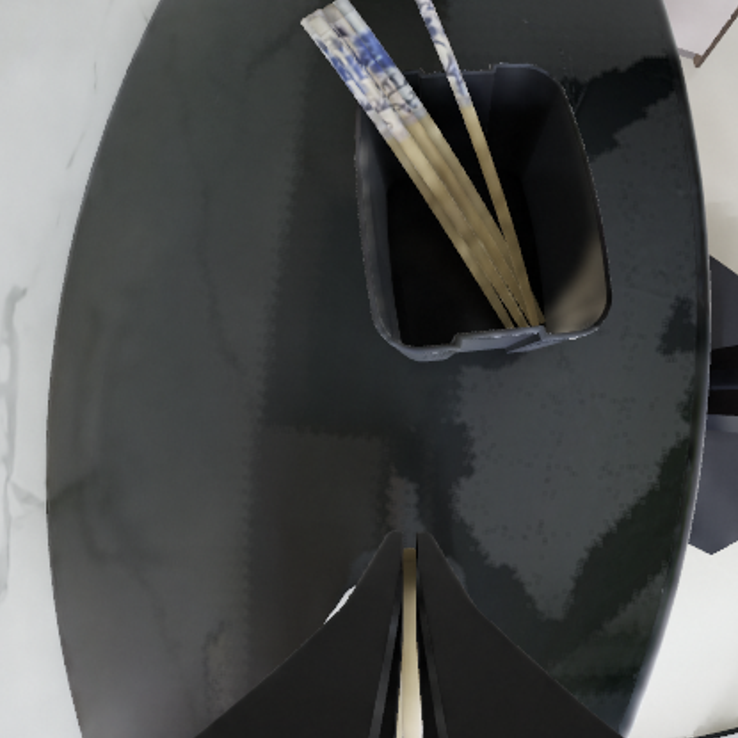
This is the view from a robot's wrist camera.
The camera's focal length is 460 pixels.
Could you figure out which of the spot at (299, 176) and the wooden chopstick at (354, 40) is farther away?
spot at (299, 176)

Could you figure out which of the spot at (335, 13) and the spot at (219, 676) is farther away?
spot at (219, 676)

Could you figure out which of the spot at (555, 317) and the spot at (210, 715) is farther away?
spot at (210, 715)

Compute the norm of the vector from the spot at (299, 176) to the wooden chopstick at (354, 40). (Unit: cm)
15.8

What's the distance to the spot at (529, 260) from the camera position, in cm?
30.5

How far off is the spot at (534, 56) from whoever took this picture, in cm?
31.6

